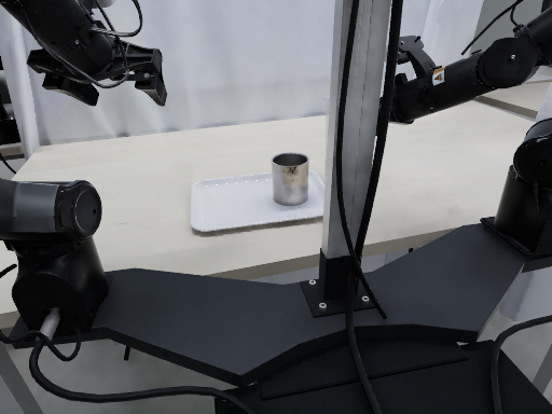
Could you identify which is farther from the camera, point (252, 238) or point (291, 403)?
point (252, 238)

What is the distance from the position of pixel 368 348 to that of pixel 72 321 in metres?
0.309

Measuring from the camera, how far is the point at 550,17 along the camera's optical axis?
402 mm

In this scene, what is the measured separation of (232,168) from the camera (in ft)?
2.775

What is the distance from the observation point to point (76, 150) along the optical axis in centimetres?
98.6

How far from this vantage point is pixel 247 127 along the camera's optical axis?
3.638 feet

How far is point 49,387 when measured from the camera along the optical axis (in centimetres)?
31.5

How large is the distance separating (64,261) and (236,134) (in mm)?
748

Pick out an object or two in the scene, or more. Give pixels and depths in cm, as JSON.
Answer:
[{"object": "silver metal cup", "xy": [297, 181], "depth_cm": 65.7}, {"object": "white tray", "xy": [245, 197], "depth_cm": 71.5}]

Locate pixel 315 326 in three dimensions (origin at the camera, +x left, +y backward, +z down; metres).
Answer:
(-0.042, -0.389, 0.126)

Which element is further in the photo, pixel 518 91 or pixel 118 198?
pixel 518 91

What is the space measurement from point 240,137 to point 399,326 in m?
0.755

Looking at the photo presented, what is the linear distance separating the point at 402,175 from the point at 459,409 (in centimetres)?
53.1

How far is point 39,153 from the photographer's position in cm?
97.4

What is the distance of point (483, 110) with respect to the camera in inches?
46.62

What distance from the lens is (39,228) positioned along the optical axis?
0.322 m

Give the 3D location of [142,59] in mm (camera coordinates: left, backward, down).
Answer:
(155, -427, -171)
